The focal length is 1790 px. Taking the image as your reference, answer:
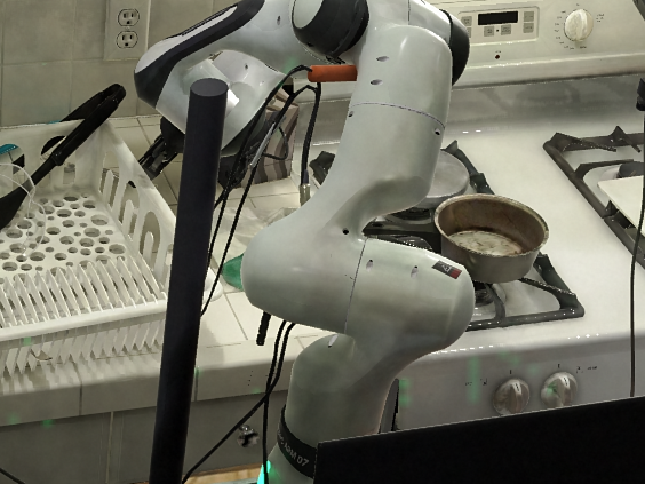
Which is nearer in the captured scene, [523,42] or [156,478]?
[156,478]

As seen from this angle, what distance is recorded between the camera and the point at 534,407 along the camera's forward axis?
252.6cm

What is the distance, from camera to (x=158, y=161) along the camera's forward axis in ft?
8.411

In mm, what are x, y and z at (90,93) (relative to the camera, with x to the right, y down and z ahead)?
(-363, -233, 2783)

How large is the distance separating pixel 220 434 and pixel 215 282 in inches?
14.76

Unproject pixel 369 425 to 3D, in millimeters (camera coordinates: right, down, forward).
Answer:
(53, 206, 2024)

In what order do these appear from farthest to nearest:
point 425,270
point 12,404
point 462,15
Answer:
1. point 462,15
2. point 12,404
3. point 425,270

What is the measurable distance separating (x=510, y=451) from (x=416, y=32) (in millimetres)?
523

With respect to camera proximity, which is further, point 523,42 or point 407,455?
point 523,42

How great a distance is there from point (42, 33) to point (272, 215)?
1.473 feet

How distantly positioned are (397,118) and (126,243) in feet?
2.307

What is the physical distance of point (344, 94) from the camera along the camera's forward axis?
277.0 cm

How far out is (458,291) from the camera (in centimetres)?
191.4

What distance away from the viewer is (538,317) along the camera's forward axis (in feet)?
8.307

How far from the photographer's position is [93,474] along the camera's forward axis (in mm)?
2413

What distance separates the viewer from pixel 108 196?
2.586 meters

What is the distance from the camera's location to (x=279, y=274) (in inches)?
75.56

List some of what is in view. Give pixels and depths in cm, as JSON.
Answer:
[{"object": "brown pot", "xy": [471, 237], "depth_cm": 264.2}]
